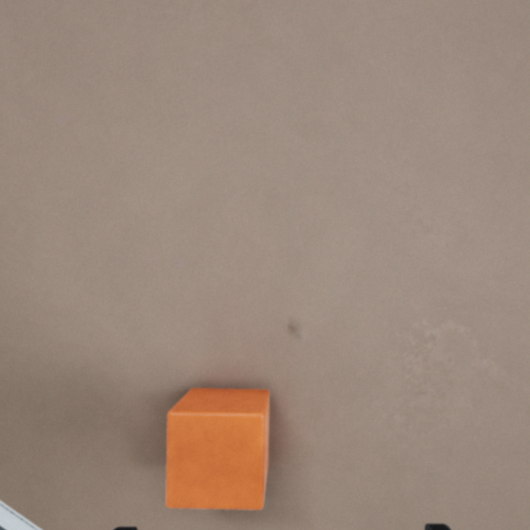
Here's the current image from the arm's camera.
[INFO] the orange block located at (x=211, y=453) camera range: 19.5 cm
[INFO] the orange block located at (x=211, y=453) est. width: 5.2 cm
